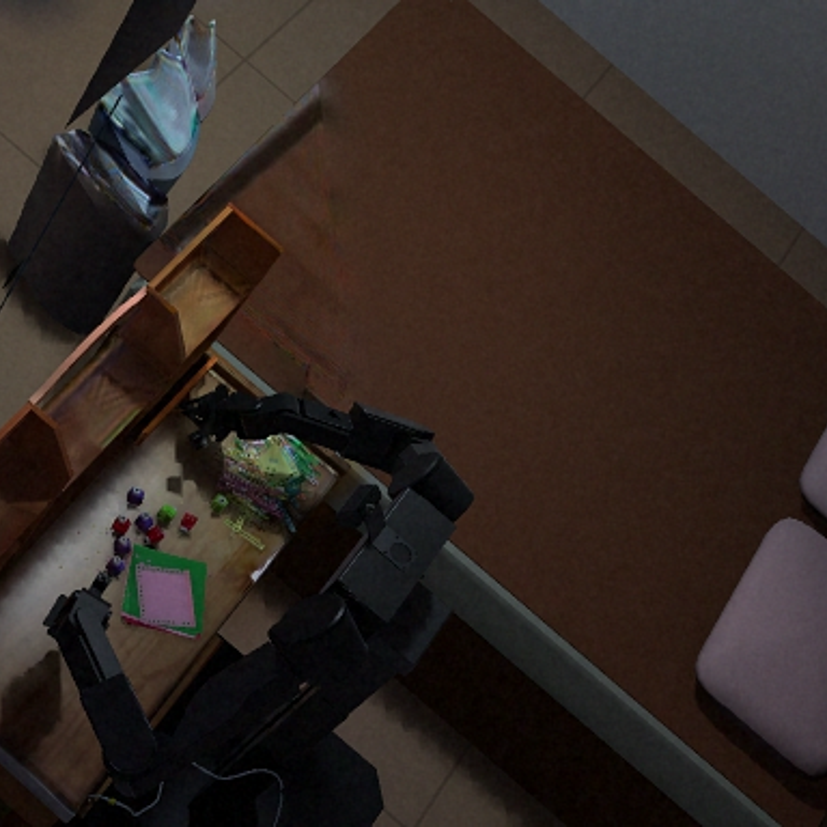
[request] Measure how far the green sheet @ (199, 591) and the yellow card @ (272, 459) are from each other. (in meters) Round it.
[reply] approximately 0.3 m
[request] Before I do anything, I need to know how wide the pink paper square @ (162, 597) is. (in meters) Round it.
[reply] approximately 0.1 m
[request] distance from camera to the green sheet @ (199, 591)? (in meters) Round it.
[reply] approximately 3.7 m
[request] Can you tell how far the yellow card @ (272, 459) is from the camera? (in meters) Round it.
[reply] approximately 3.9 m
